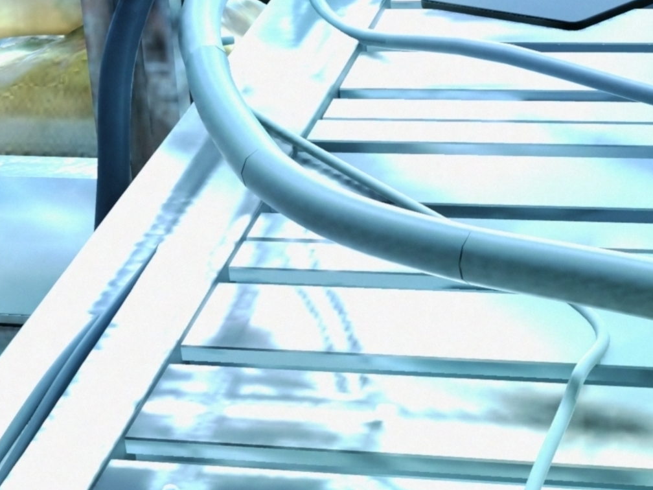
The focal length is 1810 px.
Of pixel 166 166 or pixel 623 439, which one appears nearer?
pixel 623 439

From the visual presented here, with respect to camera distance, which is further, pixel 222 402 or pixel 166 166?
pixel 166 166

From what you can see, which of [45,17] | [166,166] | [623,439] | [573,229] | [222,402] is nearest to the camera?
[623,439]

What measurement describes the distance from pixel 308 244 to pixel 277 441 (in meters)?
0.09

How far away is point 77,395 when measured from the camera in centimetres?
41.2

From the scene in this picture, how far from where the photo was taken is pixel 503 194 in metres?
0.49

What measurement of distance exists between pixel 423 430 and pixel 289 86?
0.653ft

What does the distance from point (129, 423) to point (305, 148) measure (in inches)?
5.56

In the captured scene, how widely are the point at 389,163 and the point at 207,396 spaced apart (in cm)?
12.8

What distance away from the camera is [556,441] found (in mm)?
370

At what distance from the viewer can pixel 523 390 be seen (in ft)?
1.32

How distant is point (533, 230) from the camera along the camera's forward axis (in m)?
0.47

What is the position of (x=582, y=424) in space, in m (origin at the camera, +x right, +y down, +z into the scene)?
(0.055, 0.038, 0.387)

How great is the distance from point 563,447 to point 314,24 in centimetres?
26.6

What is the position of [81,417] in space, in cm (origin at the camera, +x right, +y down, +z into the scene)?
(-5.5, 3.8, 40.4)

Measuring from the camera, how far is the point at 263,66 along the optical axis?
58.3 centimetres

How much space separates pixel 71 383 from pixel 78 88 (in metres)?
0.32

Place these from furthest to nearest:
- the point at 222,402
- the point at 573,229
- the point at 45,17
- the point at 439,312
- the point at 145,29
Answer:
the point at 45,17 → the point at 145,29 → the point at 573,229 → the point at 439,312 → the point at 222,402

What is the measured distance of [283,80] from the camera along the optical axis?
57.1 cm

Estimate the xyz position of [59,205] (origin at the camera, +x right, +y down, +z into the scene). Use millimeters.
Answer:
(-94, -14, 640)

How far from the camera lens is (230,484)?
0.38 meters

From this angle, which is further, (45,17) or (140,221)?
(45,17)

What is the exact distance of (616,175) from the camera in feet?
1.62
